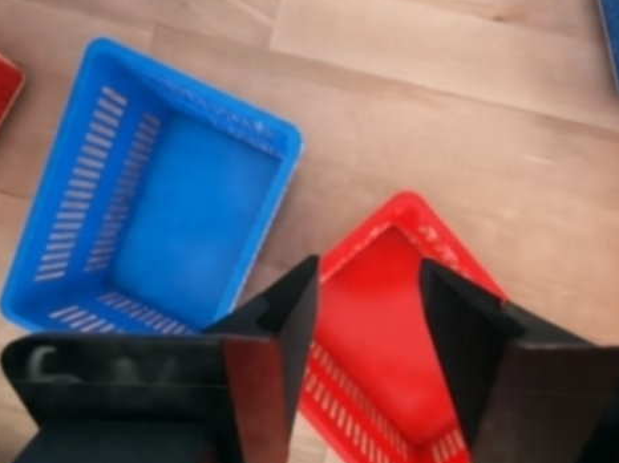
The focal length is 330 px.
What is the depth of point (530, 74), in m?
0.20
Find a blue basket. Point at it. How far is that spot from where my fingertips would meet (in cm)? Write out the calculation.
Where the fingertips would meet: pixel (370, 271), depth: about 11.4 cm
Blue basket: pixel (187, 210), depth: about 22.3 cm
Ahead = object depth - fingertip depth = 22.3 - 11.4 = 10.9 cm
Right of the fingertips: about -11.1 cm
Down from the fingertips: about -3.4 cm
Straight-line distance = sqrt(ahead^2 + right^2 + down^2) = sqrt(10.9^2 + (-11.1)^2 + (-3.4)^2) = 15.9 cm
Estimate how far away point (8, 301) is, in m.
0.17
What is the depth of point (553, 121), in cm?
20.3
